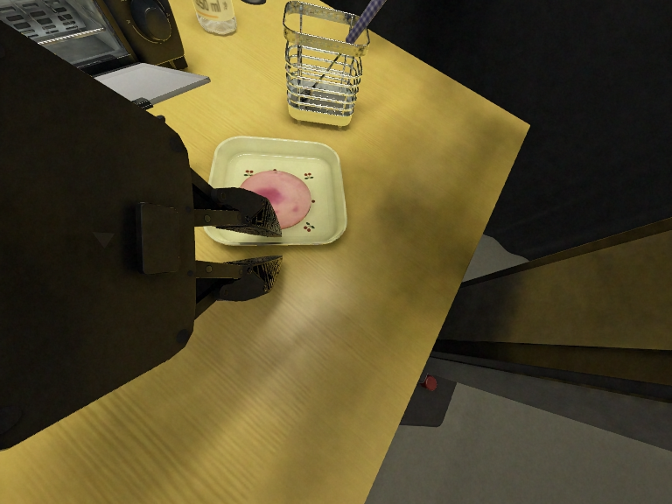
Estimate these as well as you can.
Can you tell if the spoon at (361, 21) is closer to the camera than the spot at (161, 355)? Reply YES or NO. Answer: NO
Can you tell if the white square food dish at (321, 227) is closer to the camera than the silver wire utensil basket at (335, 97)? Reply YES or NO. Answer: YES
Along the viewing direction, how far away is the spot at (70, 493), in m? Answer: 0.134 meters
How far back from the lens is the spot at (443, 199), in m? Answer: 0.296 meters
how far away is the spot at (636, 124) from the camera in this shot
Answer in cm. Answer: 61.1 centimeters
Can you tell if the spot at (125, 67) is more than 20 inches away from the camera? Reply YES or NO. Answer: NO
